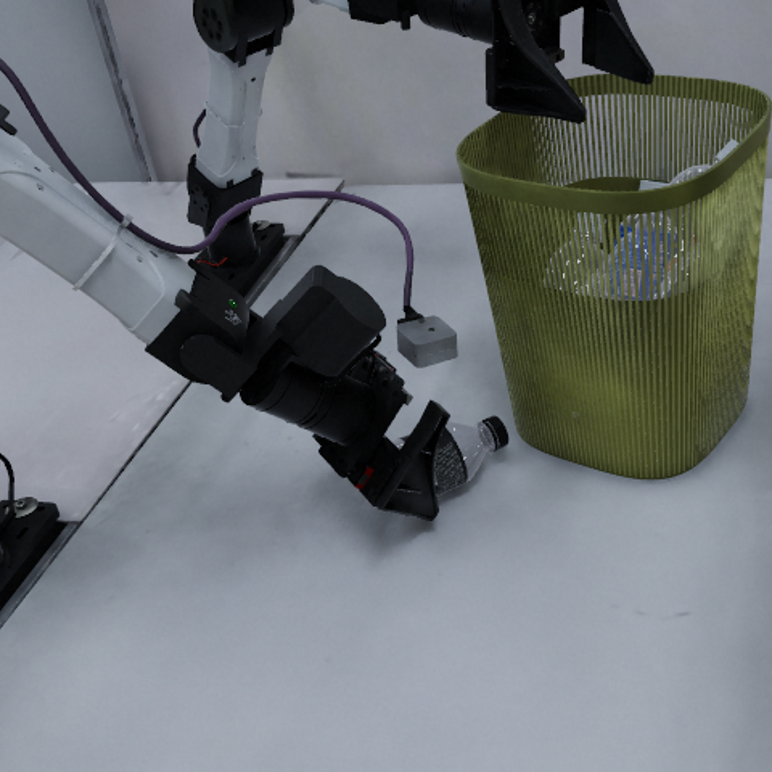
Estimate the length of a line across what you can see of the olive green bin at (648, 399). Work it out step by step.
True size ≈ 24.8 cm
Edge pixels: (480, 262), (755, 285)
Size in the image = √((755 − 480)² + (285 − 262)²) = 276 px
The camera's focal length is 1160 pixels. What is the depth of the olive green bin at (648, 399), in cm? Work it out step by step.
Distance from the camera = focal length × true size / size in the image = 1160 × 24.8 / 276 = 104.2 cm
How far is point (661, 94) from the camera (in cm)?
109.5
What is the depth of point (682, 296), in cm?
94.9
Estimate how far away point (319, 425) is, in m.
0.962
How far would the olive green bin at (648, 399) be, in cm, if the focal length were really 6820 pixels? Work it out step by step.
Distance from the camera = focal length × true size / size in the image = 6820 × 24.8 / 276 = 612.8 cm
